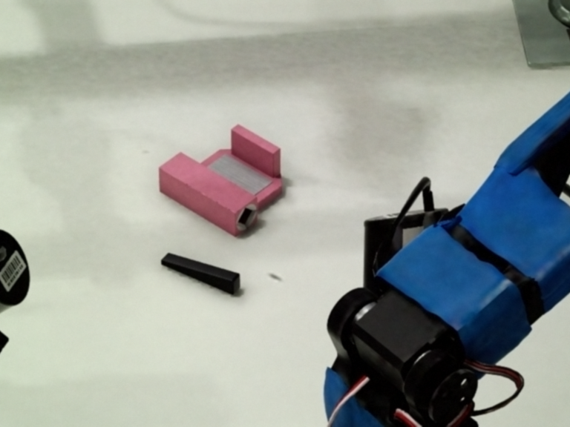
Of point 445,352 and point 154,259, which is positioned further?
point 154,259

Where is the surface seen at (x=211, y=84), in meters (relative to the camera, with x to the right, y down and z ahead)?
(-0.040, -0.070, 1.581)

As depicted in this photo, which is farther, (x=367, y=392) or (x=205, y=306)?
(x=205, y=306)

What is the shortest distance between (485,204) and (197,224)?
36.0 cm

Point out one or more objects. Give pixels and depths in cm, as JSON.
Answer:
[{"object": "wedge", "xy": [229, 278], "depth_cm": 144.9}]

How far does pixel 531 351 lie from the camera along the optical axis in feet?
4.68

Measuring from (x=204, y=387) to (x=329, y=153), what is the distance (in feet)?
0.61

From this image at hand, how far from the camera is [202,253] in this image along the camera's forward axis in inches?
58.20

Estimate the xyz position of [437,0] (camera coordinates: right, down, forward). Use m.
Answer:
(0.086, -0.121, 1.639)

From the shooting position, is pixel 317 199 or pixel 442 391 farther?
pixel 317 199

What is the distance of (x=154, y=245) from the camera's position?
148.3 cm

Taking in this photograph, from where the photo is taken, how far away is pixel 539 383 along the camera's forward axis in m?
1.41

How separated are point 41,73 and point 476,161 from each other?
246 millimetres

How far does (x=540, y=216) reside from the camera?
114.9cm

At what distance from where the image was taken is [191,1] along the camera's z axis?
163.7 centimetres

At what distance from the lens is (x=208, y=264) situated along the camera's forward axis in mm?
1460

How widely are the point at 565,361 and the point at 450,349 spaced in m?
0.30

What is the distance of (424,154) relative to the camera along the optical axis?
5.045 ft
